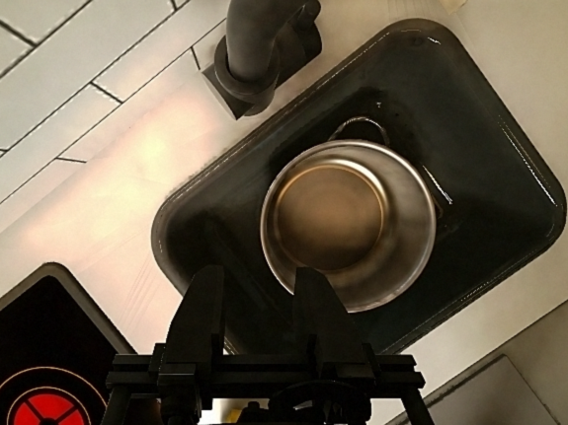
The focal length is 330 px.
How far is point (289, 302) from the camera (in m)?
0.286
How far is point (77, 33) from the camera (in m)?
0.114
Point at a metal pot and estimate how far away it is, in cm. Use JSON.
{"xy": [326, 199], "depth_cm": 27.6}
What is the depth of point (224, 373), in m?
0.103
